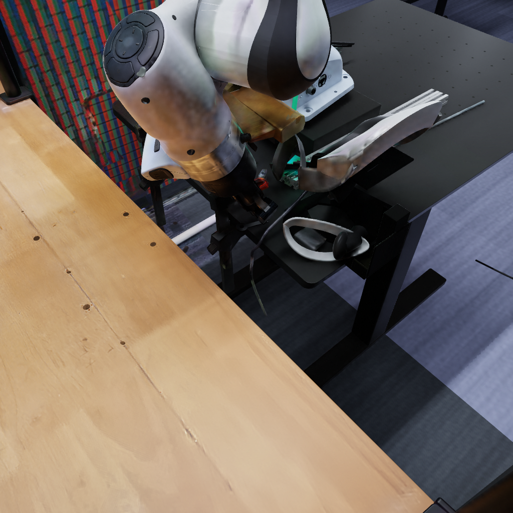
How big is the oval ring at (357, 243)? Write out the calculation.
Actual size ≈ 12.5 cm
Edge pixels: (284, 235), (369, 247)
Size in pixels = √((369 − 284)² + (247 − 235)²) = 86 px
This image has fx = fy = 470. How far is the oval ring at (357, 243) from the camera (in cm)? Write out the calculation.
Depth = focal length × actual size ÷ size in pixels = 470 × 12.5 ÷ 86 = 68.3 cm
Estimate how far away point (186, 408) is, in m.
0.526
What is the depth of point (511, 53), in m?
1.120
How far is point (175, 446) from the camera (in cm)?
49.9
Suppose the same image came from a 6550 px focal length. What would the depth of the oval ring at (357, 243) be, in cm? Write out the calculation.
Depth = focal length × actual size ÷ size in pixels = 6550 × 12.5 ÷ 86 = 952.0 cm
